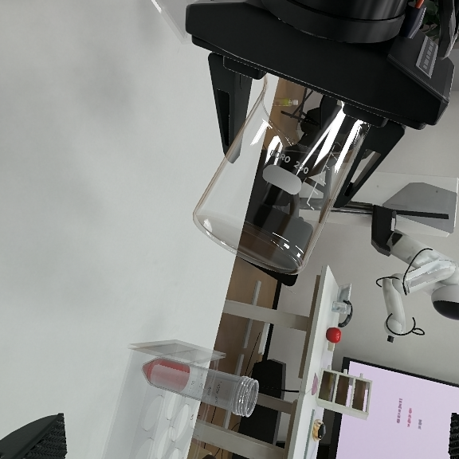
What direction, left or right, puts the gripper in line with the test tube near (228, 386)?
left
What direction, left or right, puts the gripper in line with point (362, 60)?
right
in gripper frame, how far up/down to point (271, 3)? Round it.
13cm up
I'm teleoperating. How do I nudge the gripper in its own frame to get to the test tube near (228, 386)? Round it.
3cm to the left, 11cm down, 19cm forward
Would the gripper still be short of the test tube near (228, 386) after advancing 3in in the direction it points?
yes
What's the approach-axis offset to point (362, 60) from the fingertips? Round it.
roughly 6cm
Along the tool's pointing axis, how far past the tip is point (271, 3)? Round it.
roughly 6cm
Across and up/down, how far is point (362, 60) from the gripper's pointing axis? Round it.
4cm to the right, 11cm up
